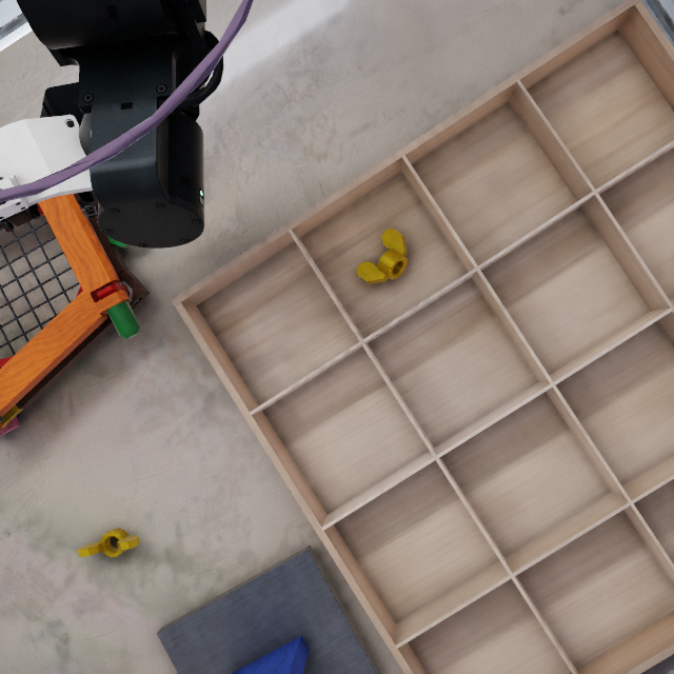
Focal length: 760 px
the spot at pixel column 368, row 173 distance from the wing nut at column 391, row 268: 7.9cm
the cap at column 126, row 323 observed depth: 62.2cm
distance camera to the spot at pixel column 126, row 623: 67.3cm
